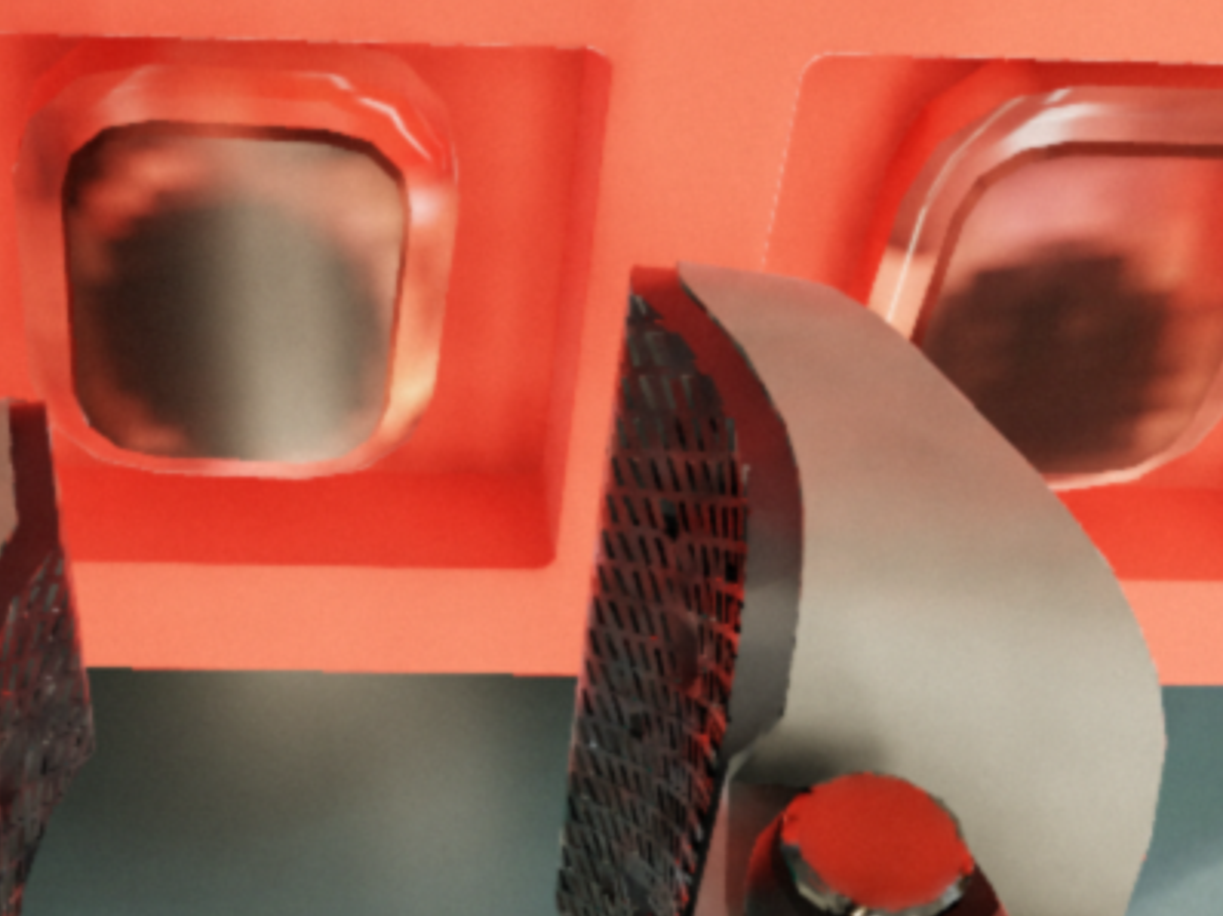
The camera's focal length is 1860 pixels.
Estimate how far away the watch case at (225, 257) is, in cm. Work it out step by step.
True size ≈ 3.2 cm
Endpoints: (18, 252), (451, 263)
Size in pixels = sqrt((451 - 18)^2 + (263 - 252)^2) = 433 px
Distance from the camera = focal length * true size / size in pixels = 1860 * 3.2 / 433 = 13.7 cm
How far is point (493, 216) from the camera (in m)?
0.15
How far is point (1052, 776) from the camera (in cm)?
8.6
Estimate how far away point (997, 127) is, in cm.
13.1
